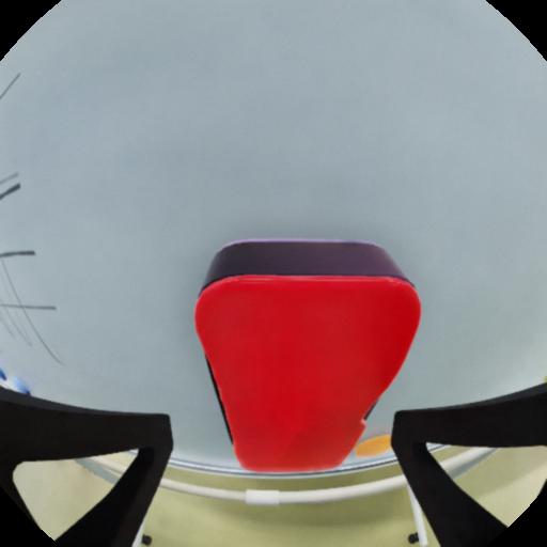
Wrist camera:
left shift needed to align gripper with the orange magnet at pixel x=373, y=449? Answer in JSON. Answer: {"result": false}
Along the approach direction, how far must the gripper still advance to reach the orange magnet at pixel x=373, y=449 in meters? Answer in JSON. Answer: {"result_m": 0.05}
Is point x=487, y=387 on the left or right of the gripper as seen in the photo? Answer in JSON. Answer: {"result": "right"}
Where do I need to move, side to side and up and down, to be pointing at point x=456, y=364 in meters? Answer in JSON. Count right and up as positive. Answer: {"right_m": 0.08, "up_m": 0.01}
How far do I shift left or right to line up with point x=190, y=393 in meters? Answer in JSON. Positive means right. Answer: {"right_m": -0.04}
What is the vertical displacement of the orange magnet at pixel x=373, y=449 from the gripper axis in the gripper frame in meters? Answer in JSON. Use signs: + is up. Answer: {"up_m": -0.04}
Distance the end effector must still advance to draw level with point x=487, y=387 in meters? Answer in JSON. Answer: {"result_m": 0.04}
